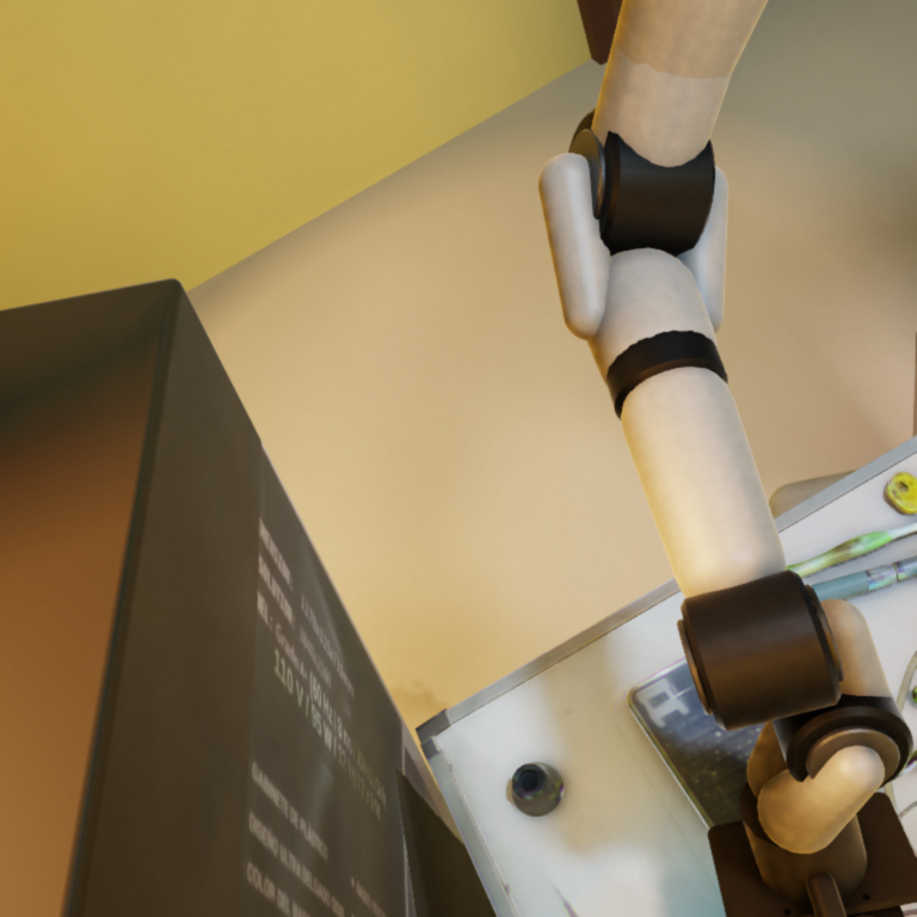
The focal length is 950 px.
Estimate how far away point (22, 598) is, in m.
0.366
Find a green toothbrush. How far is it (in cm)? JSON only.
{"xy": [875, 537], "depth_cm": 71.9}
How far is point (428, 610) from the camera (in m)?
1.736
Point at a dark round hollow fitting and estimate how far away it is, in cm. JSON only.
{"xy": [536, 797], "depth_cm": 68.0}
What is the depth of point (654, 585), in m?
1.612
